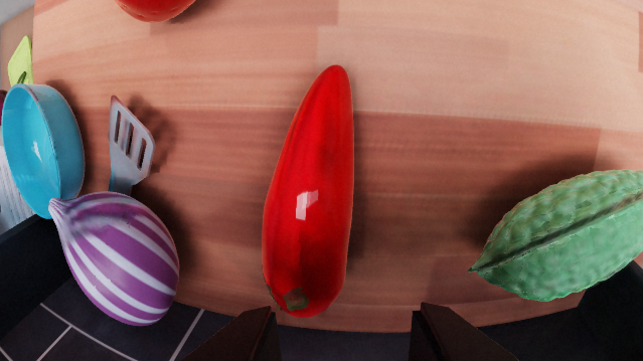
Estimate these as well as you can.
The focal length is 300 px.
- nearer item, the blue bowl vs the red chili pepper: The red chili pepper.
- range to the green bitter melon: 62 millimeters.
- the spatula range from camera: 110 millimeters.
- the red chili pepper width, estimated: 26 millimeters.
